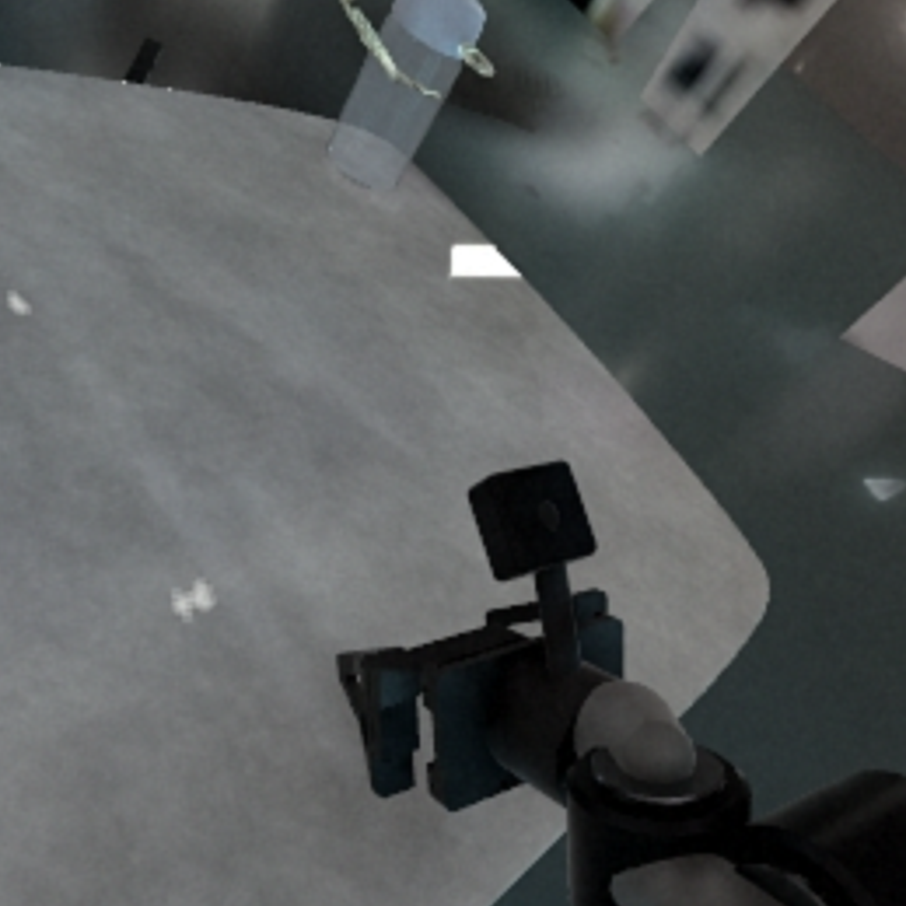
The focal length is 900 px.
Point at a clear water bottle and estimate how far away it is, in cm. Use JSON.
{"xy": [411, 75], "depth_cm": 77.3}
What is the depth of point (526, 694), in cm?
36.5
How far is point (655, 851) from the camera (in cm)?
26.8
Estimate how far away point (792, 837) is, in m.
0.247
